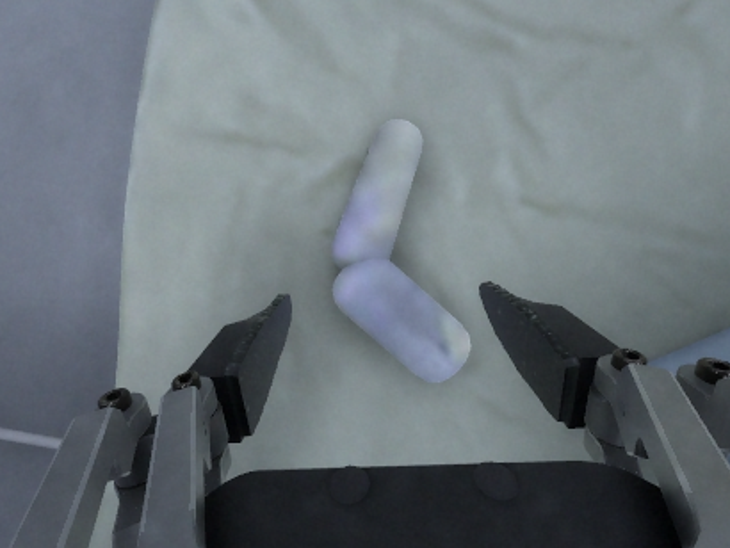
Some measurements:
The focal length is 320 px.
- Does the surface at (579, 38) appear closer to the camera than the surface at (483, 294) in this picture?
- no
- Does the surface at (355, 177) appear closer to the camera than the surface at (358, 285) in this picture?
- no
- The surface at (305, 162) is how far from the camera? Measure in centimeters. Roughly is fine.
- roughly 24 cm
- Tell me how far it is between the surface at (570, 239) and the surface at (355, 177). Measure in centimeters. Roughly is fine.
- roughly 17 cm
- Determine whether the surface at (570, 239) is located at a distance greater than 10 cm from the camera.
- yes
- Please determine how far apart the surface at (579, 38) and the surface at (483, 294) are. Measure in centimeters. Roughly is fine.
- roughly 25 cm
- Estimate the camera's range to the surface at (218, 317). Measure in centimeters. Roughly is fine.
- roughly 24 cm
